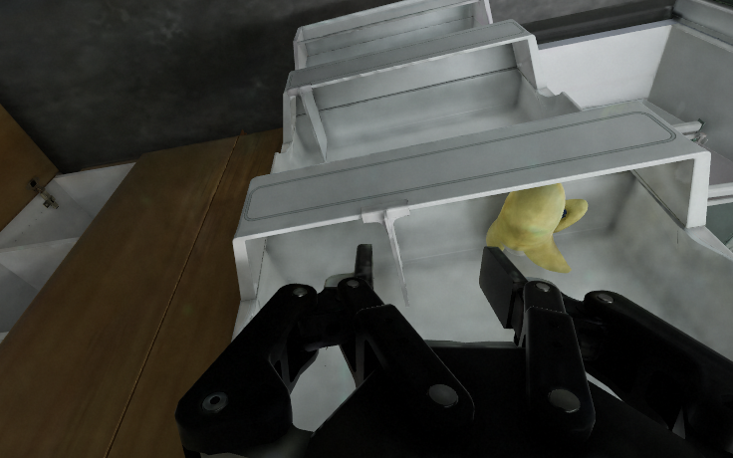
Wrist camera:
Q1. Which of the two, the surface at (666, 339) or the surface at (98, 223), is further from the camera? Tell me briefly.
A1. The surface at (98, 223) lies farther out.

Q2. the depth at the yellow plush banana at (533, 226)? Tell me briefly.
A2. 33.6 cm or so.

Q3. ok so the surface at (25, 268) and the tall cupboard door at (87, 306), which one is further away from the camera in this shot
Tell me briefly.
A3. The surface at (25, 268) is further.

